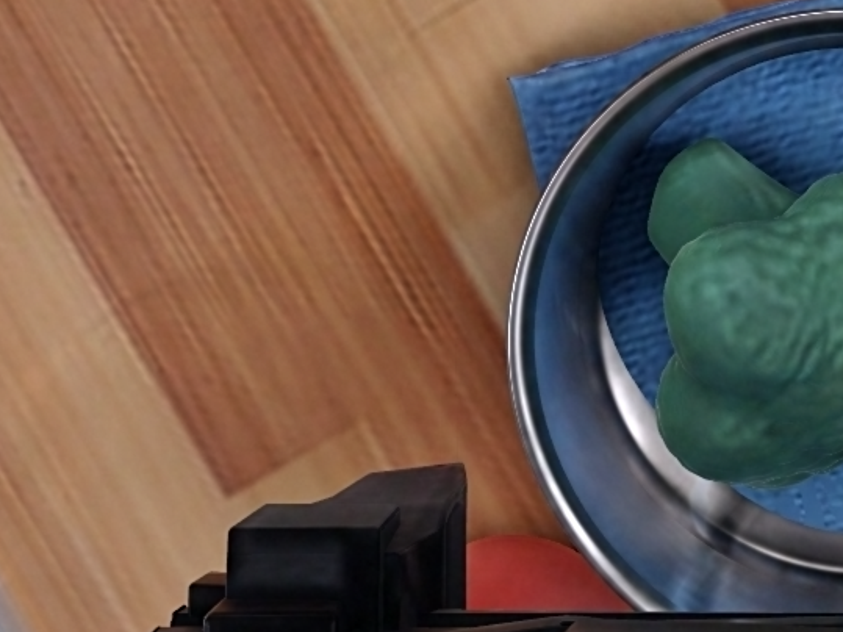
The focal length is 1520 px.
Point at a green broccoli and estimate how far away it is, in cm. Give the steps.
Location: (768, 271)
Edges: (770, 489), (835, 173)
Size in the image = sqrt((835 - 770)^2 + (489 - 173)^2) = 323 px
Physical size ≈ 4.3 cm
Depth = focal length * physical size / size in the image = 1520 * 4.3 / 323 = 20.2 cm
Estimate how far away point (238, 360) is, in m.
0.264
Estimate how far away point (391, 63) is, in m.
0.251
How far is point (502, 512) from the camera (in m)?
0.258
